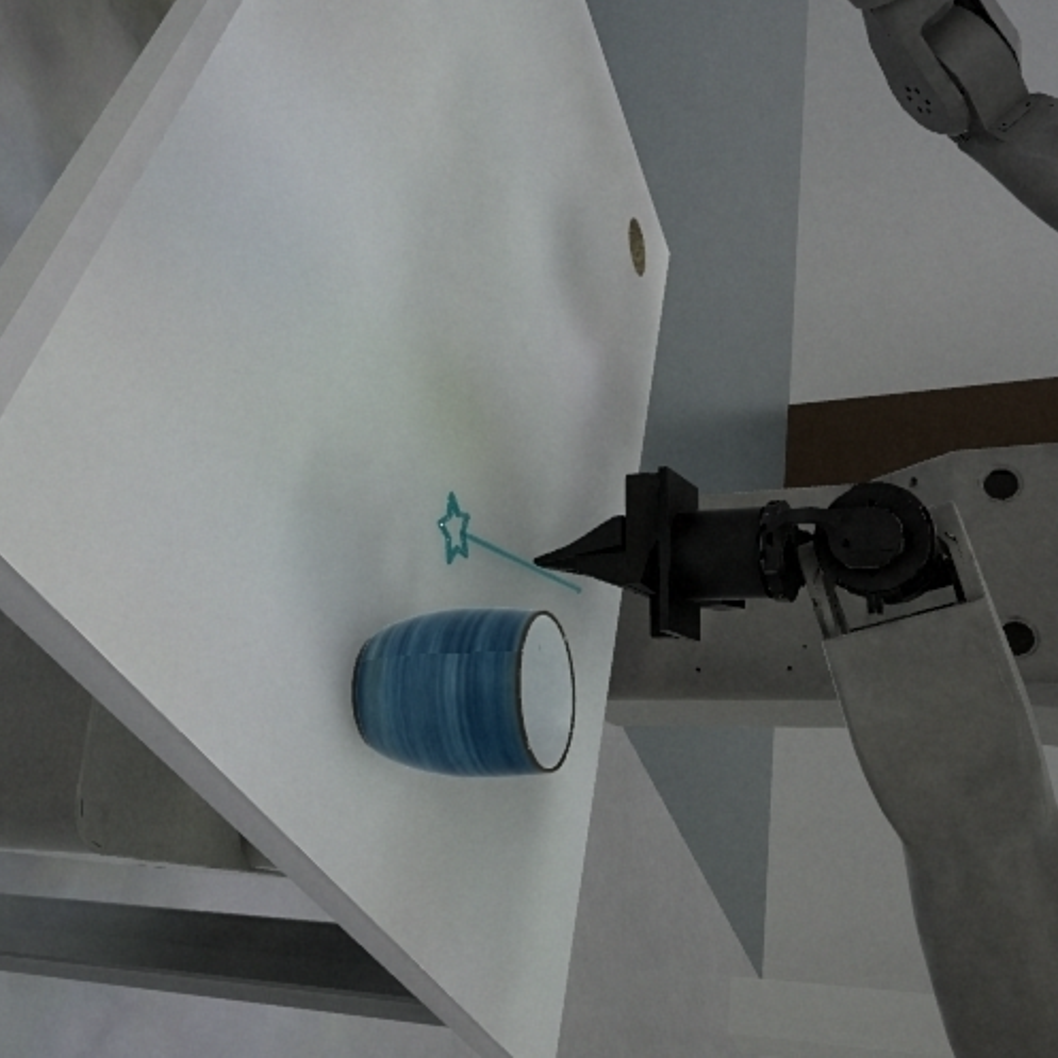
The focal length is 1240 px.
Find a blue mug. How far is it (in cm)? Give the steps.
Position in the image: (416, 709)
Endpoints: (351, 692), (574, 692)
Size in the image = 574 - 351 = 223 px
True size ≈ 11.3 cm
Depth = focal length × true size / size in the image = 1240 × 11.3 / 223 = 62.8 cm
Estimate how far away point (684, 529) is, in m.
0.766
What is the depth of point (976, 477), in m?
0.962
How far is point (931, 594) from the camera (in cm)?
96.3
